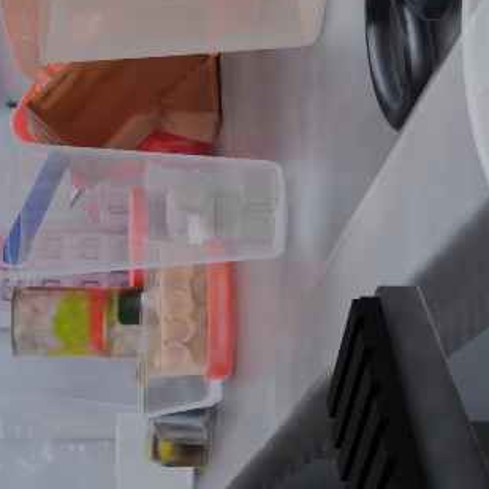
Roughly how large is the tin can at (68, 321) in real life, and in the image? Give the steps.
Actual size ≈ 11.1 cm
Endpoints: (11, 321), (109, 321)
Apparent size = 109 − 11 = 98 px
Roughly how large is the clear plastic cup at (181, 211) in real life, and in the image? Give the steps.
Actual size ≈ 16.1 cm
Endpoints: (5, 211), (287, 211)
Apparent size = 287 − 5 = 282 px
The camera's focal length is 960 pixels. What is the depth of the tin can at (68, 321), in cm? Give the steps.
Distance from the camera = focal length × actual size / apparent size = 960 × 11.1 / 98 = 108.7 cm
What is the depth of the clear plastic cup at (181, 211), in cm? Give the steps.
Distance from the camera = focal length × actual size / apparent size = 960 × 16.1 / 282 = 54.8 cm
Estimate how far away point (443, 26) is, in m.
0.280
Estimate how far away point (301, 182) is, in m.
0.508
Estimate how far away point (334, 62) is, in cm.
42.6
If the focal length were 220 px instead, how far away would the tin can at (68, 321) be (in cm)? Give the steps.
Distance from the camera = focal length × actual size / apparent size = 220 × 11.1 / 98 = 24.9 cm
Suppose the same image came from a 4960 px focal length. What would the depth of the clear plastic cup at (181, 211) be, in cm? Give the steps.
Distance from the camera = focal length × actual size / apparent size = 4960 × 16.1 / 282 = 283.2 cm
